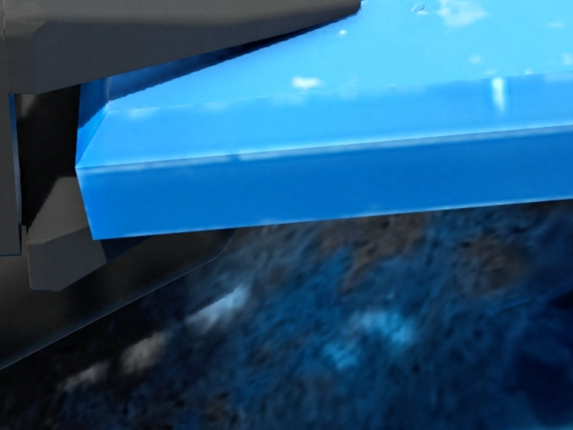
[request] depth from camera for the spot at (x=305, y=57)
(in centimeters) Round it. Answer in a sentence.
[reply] In this image, the depth of the spot at (x=305, y=57) is roughly 33 centimetres.
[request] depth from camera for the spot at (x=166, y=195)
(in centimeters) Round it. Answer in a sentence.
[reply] Along the camera's viewing axis, the spot at (x=166, y=195) is 33 centimetres out.
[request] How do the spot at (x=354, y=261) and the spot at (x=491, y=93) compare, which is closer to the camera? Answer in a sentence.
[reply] The nearer to the camera, of the spot at (x=354, y=261) and the spot at (x=491, y=93), is the spot at (x=491, y=93).
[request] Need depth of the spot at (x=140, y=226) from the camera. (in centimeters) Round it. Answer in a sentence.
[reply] The spot at (x=140, y=226) lies at roughly 34 centimetres from the camera.
